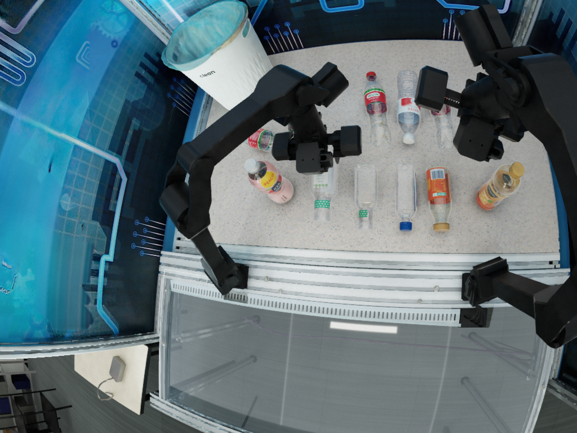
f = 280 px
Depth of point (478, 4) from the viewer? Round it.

~51 cm

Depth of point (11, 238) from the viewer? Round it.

~39 cm

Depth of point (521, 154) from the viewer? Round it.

~55 cm

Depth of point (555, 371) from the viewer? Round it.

~39 cm

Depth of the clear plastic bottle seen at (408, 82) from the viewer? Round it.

~63 cm

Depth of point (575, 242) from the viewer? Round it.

~15 cm

